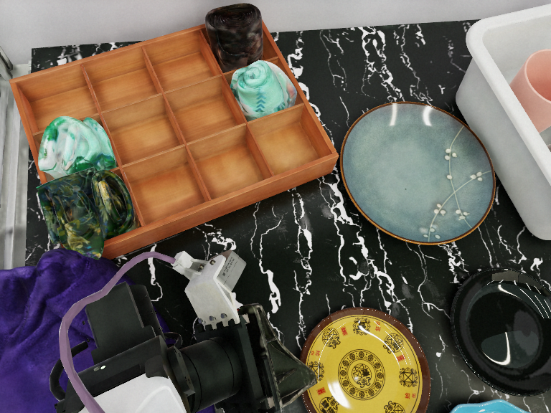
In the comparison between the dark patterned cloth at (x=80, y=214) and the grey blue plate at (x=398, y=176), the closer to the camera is the dark patterned cloth.
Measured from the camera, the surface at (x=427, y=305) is 23 inches away.
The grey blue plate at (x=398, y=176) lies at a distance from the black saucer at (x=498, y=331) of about 9 inches.
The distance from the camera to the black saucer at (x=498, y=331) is 22 inches.
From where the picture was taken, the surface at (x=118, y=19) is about 26 inches away.
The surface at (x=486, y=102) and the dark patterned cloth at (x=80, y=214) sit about 21 inches from each other.
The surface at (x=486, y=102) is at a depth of 24 inches.
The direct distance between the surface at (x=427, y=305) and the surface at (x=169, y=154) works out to 15 inches.
